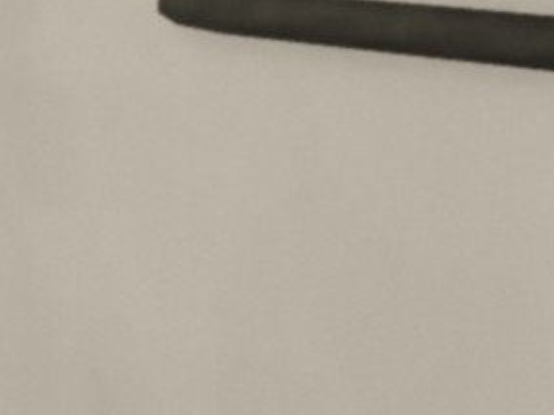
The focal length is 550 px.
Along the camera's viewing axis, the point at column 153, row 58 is 8 cm out.
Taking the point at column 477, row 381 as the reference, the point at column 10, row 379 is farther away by 4 cm.
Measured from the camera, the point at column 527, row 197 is 8 cm away.
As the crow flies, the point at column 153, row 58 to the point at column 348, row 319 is 5 cm.
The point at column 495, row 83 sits 7 cm from the camera.
